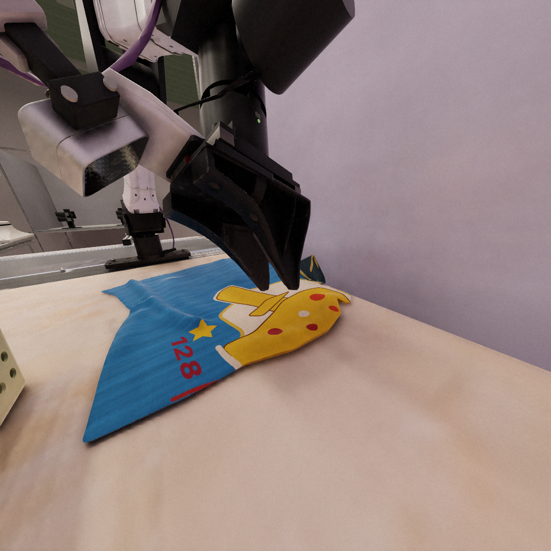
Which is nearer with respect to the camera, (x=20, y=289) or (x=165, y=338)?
(x=165, y=338)

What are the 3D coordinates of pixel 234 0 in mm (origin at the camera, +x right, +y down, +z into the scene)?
(-25, -170, 108)

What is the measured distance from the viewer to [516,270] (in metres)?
0.185

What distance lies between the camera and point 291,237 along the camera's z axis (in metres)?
0.169

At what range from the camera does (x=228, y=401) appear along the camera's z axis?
0.414 feet

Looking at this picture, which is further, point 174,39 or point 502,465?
point 174,39

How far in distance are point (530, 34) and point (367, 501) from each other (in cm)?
36.7

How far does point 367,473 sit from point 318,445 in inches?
0.99

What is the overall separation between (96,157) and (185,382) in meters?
0.149

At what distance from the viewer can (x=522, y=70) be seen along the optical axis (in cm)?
15.8

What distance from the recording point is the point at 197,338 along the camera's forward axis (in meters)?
0.184

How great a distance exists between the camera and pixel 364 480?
3.44 inches

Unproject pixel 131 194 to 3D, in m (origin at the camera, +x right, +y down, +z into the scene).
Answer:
(-0.321, -0.181, 0.390)

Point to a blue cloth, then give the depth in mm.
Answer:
(181, 321), 204 mm

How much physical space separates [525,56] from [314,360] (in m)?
0.329

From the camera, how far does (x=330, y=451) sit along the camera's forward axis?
98 mm

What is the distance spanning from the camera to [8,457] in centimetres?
10.1

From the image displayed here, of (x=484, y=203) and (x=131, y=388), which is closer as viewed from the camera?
(x=131, y=388)
